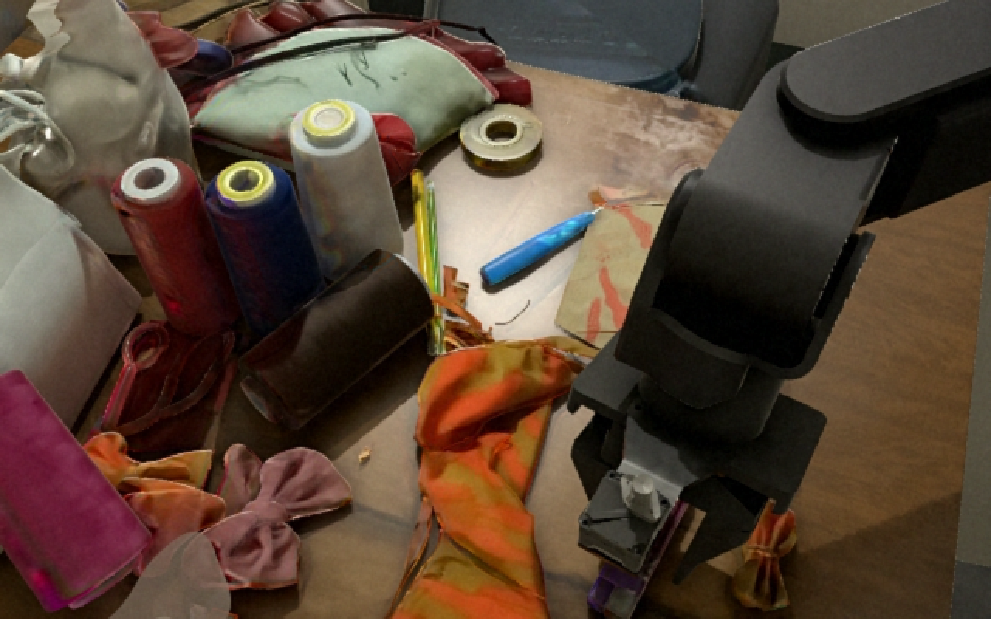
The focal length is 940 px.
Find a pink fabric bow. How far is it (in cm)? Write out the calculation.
Location: (313, 483)
Edges: (255, 589), (297, 447)
Span in the image = sqrt((297 - 255)^2 + (589 - 447)^2) = 148 px
Physical span: about 7.9 cm
Distance = focal length * physical span / span in the image = 940 * 7.9 / 148 = 50.2 cm
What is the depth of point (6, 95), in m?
0.540
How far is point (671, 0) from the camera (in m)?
0.879
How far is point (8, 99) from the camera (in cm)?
54.0
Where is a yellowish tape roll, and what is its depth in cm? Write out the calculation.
Location: (490, 119)
Edges: (460, 136), (543, 136)
Span in the image = 543 - 460 = 83 px
Physical span: about 5.8 cm
Distance = focal length * physical span / span in the image = 940 * 5.8 / 83 = 65.7 cm
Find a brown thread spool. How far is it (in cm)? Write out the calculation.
Location: (377, 285)
Edges: (253, 405), (419, 272)
Span in the image = sqrt((419 - 253)^2 + (405 - 272)^2) = 213 px
Physical span: about 11.7 cm
Distance = focal length * physical span / span in the image = 940 * 11.7 / 213 = 51.6 cm
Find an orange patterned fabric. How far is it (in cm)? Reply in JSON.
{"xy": [486, 570], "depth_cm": 47.3}
